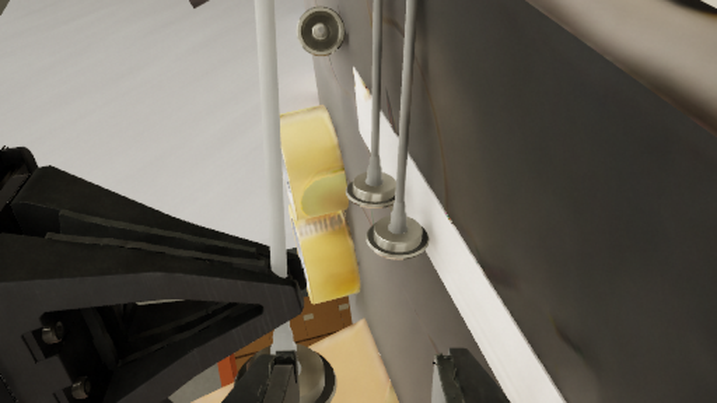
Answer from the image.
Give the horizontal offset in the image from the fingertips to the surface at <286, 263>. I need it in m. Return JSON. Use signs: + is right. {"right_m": -0.022}
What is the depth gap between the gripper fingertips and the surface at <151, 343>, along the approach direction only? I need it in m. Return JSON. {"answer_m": 0.087}
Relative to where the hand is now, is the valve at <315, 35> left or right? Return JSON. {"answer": "left"}
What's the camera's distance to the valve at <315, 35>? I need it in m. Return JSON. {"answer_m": 0.459}
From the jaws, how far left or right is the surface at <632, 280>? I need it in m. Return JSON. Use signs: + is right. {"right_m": 0.065}
